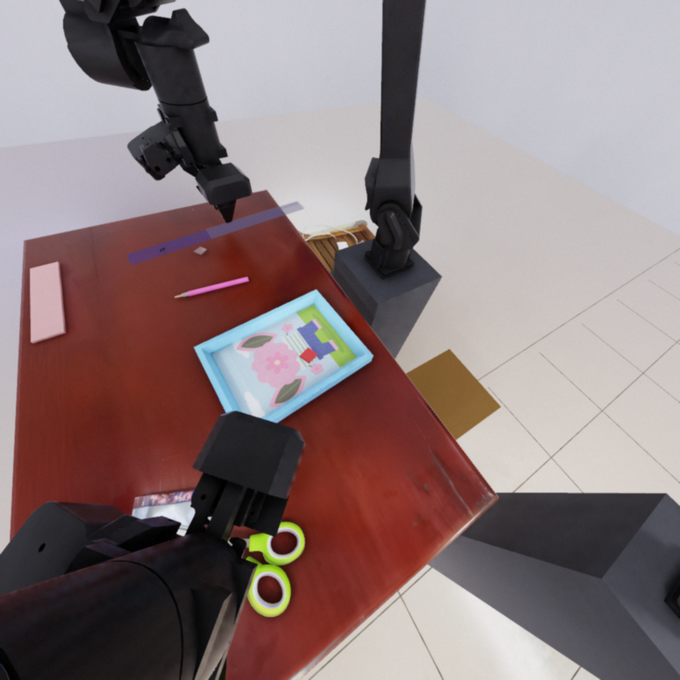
Operator: Let me know the depth of the green handled scissors @ <260, 546>. Use cm.
Robot: 22.7 centimetres
Operator: Let me know the depth of the pink card @ <42, 291>. Use cm.
Robot: 36.0 centimetres
Operator: Let me know the depth of the clear purple ruler @ <193, 238>. Use cm.
Robot: 44.3 centimetres
